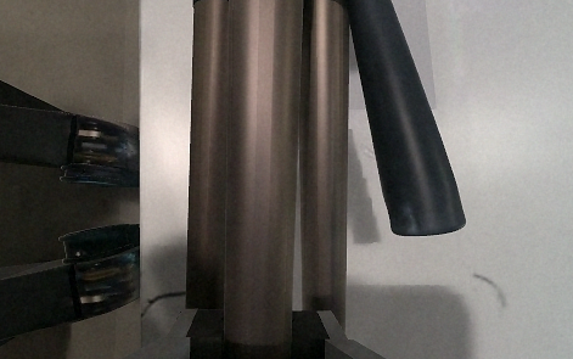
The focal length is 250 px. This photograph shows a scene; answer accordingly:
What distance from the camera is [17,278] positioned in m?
0.304

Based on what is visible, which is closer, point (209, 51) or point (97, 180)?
point (209, 51)

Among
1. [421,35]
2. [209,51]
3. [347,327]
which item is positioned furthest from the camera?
[421,35]

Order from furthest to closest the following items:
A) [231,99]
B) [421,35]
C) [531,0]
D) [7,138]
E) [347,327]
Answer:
[7,138] → [531,0] → [421,35] → [347,327] → [231,99]

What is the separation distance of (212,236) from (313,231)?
0.042 meters

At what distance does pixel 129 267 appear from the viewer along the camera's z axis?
359 millimetres

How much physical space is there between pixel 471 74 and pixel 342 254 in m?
0.210

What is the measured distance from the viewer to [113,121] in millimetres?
358

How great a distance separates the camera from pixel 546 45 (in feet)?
0.795

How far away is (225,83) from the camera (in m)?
0.092

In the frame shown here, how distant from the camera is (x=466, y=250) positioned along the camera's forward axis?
0.214m

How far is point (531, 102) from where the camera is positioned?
0.771 ft

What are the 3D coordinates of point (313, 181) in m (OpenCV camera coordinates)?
(0.009, 0.001, 0.100)

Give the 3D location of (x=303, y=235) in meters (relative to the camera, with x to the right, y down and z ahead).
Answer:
(0.005, 0.024, 0.108)

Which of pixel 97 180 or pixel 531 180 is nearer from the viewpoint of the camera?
pixel 531 180

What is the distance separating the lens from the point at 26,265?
377 millimetres

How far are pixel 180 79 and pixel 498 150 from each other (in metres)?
0.260

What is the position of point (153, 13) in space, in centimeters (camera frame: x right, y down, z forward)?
(-10.4, -12.6, 18.0)

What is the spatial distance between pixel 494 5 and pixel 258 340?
0.313 m

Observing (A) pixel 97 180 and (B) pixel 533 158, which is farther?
(A) pixel 97 180

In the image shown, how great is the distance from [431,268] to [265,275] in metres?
0.191

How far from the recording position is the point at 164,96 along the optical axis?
0.582 ft

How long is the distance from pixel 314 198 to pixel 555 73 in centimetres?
27.4
